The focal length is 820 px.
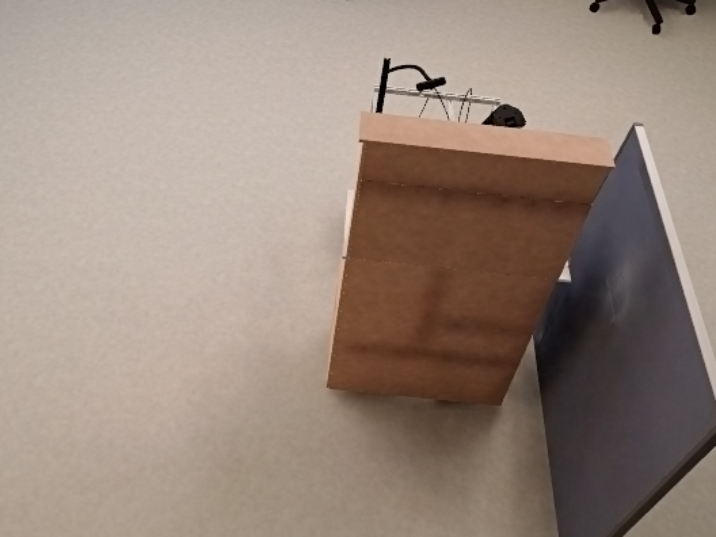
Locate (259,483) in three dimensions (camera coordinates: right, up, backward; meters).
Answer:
(-0.310, -0.676, -2.578)

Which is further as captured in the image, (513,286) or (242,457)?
(242,457)

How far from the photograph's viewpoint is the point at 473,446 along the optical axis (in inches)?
108.37

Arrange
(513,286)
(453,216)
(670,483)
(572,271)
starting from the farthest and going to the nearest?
(572,271) → (513,286) → (453,216) → (670,483)

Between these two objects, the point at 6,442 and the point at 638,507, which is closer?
the point at 638,507

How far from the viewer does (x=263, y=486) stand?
2.57 meters

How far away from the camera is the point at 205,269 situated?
10.271 feet

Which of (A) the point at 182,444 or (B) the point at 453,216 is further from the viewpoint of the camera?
(A) the point at 182,444

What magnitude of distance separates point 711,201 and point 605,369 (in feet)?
5.51

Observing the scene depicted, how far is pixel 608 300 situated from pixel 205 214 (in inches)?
64.76

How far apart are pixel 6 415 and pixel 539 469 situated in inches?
68.89

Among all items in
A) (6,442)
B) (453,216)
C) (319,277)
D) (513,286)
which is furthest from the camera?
(319,277)

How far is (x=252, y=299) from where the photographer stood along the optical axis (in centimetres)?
306.1

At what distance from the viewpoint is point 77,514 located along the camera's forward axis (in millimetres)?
2445

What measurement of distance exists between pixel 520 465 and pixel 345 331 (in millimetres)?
744

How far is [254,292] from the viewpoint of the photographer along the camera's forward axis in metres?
3.08

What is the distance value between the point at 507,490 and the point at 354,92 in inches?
82.77

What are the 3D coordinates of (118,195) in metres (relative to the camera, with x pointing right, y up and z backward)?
(-0.985, 0.299, -3.337)

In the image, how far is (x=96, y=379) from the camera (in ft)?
9.05

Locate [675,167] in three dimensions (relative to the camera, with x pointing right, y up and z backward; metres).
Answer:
(1.484, 0.472, -3.854)

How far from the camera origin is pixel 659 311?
2.14m

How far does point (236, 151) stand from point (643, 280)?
1.96m

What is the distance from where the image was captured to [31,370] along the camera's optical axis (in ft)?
9.03
